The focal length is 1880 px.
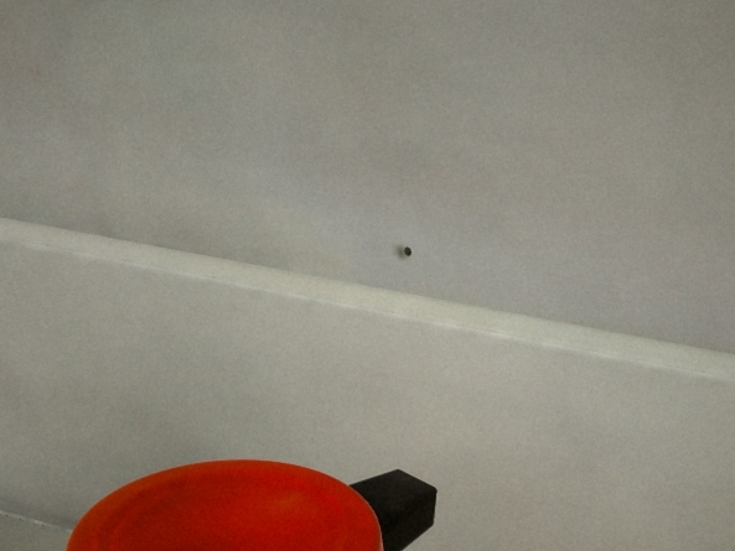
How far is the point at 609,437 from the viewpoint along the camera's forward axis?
710 mm

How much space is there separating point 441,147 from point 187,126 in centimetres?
11.7

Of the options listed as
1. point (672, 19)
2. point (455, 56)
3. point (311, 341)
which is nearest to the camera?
point (672, 19)

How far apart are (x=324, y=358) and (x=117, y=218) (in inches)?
4.63

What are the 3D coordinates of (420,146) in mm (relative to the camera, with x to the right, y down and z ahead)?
(20, -49, 719)

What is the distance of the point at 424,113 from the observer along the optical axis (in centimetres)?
71.2

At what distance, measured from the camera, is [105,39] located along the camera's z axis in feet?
2.540

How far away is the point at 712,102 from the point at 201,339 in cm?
25.1

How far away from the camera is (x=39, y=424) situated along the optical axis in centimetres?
86.3

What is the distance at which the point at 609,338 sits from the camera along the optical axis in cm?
70.5

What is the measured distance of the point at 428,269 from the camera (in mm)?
741

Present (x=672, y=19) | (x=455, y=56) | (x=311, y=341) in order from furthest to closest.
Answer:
(x=311, y=341) → (x=455, y=56) → (x=672, y=19)

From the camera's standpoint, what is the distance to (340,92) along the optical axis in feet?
2.386

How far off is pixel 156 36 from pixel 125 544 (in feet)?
0.923

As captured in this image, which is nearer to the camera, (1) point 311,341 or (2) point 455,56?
(2) point 455,56

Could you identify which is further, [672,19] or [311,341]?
[311,341]

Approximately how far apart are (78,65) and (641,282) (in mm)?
257

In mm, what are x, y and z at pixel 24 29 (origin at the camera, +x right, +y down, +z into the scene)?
(-144, -104, 794)

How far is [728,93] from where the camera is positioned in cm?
64.8

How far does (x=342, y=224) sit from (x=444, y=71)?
8.6cm

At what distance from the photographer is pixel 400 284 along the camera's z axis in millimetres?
750

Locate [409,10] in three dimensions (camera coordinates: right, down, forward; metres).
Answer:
(0.016, -0.098, 0.697)
